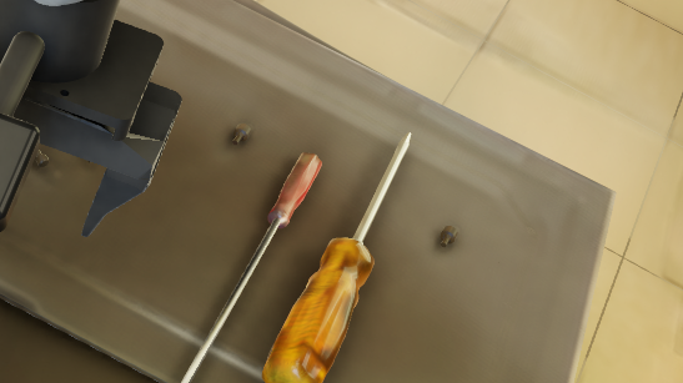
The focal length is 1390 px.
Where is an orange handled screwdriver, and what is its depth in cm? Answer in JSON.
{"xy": [297, 351], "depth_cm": 67.9}
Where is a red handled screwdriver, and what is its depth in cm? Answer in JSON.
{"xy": [305, 180], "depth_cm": 80.0}
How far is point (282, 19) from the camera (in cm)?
95.2
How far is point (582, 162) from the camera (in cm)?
237.9
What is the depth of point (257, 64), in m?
0.89
